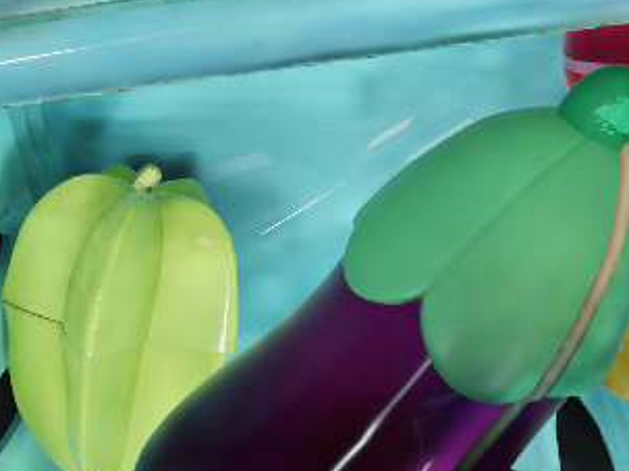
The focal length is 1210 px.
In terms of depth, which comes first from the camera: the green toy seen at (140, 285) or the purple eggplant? The purple eggplant
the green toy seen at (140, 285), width 1.9 inches
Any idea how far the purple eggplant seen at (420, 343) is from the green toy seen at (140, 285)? 5.0 inches
